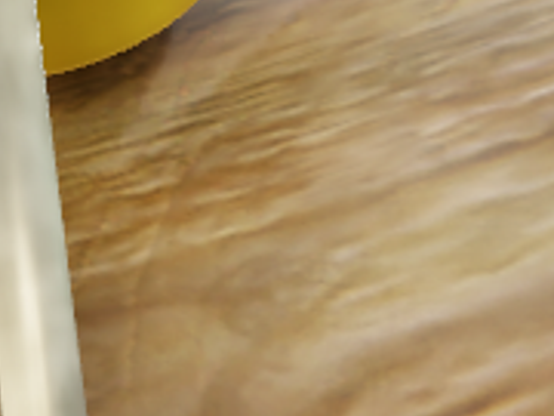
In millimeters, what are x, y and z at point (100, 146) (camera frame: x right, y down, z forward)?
(-38, -13, 247)

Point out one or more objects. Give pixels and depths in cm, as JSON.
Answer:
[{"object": "silver serving spoon", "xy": [26, 269], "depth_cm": 16.8}]

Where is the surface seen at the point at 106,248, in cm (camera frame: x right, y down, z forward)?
(-3.4, 0.8, 23.0)

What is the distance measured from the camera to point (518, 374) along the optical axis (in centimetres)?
22.0

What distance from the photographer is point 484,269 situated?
0.772 ft

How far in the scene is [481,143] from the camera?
0.845 feet

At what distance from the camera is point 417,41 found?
277 millimetres

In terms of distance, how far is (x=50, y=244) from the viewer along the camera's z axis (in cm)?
17.0

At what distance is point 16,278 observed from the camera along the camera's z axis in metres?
0.167

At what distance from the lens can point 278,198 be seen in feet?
0.795

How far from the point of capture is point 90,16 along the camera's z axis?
0.747 feet
